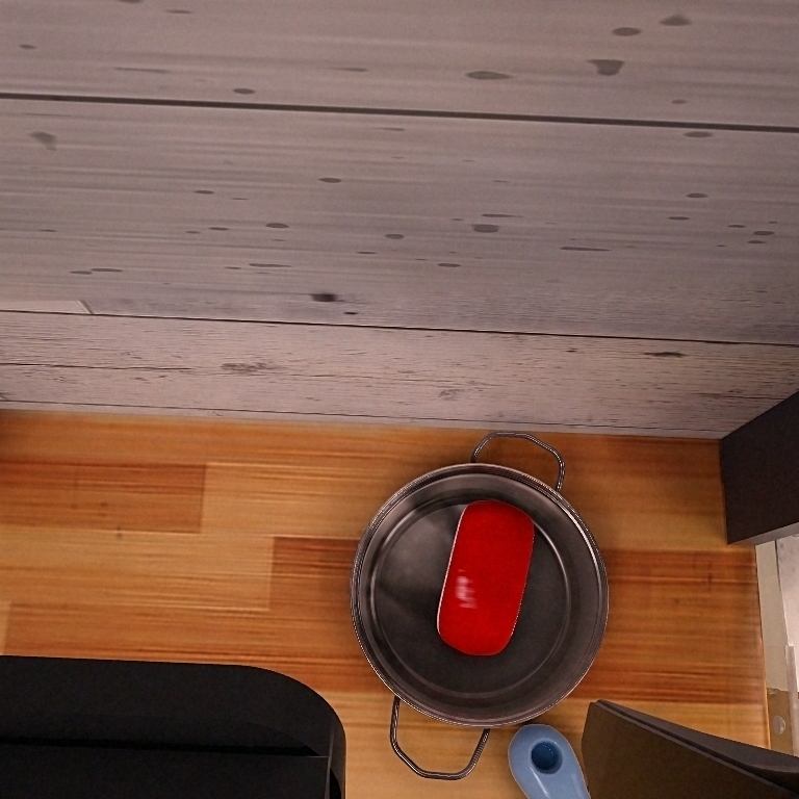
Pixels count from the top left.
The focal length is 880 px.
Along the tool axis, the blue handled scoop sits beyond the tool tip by 0.122 m.
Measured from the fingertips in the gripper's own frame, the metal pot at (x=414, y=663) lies 0.008 m to the right, 0.147 m down and 0.151 m forward.
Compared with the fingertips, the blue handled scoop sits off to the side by 0.053 m to the right.
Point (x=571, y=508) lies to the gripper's right.
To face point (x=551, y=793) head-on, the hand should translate 0.059 m to the right and 0.167 m down.
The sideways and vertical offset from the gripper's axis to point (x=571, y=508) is 0.069 m to the right and 0.085 m down.
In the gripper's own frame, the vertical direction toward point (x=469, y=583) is down.
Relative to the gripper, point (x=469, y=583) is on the right.
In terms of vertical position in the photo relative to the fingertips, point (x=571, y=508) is further up.
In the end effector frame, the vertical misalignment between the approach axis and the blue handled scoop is 0.165 m down.
